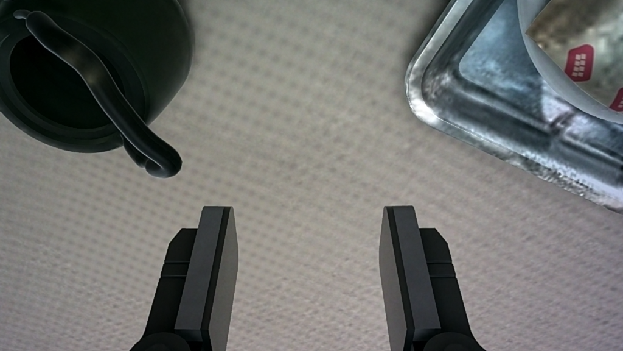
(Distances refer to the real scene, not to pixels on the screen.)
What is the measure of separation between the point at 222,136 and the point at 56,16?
5.24 inches

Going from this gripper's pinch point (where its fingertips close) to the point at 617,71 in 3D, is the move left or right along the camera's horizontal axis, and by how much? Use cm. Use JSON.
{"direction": "right", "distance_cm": 14.6}

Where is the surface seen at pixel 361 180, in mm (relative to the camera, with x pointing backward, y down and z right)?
(-379, 3, 33)

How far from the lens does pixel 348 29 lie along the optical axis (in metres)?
0.309

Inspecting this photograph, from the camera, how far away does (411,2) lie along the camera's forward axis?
0.298 m

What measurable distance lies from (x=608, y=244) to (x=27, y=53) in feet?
1.283

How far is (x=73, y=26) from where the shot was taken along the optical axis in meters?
0.250

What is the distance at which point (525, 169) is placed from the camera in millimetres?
340

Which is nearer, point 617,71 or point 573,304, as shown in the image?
point 617,71

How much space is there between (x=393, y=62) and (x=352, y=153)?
69 millimetres

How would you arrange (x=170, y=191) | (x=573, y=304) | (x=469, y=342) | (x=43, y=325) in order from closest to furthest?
(x=469, y=342) < (x=170, y=191) < (x=573, y=304) < (x=43, y=325)

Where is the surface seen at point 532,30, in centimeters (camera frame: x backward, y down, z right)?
(-27.7, -6.9, 10.6)

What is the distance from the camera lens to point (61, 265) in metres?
0.453

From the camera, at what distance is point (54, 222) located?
0.422 meters

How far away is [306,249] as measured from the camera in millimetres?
425

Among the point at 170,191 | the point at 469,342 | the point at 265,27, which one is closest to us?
the point at 469,342

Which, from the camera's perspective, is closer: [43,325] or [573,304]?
[573,304]

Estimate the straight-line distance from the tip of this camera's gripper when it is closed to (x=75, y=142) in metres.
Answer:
0.195

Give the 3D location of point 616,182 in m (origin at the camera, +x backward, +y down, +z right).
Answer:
(-0.352, 0.004, 0.186)

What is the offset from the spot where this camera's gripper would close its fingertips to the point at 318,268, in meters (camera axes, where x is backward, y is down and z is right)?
(-0.296, 0.053, 0.006)

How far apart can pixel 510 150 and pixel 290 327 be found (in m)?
0.251

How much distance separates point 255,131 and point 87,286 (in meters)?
0.218

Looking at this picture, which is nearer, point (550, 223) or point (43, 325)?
point (550, 223)

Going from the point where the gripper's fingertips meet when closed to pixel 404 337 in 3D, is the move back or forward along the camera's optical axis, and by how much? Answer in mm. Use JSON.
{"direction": "back", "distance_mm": 28}

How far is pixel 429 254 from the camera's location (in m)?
0.131

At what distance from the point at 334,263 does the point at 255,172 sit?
0.102 metres

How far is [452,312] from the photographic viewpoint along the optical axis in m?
0.119
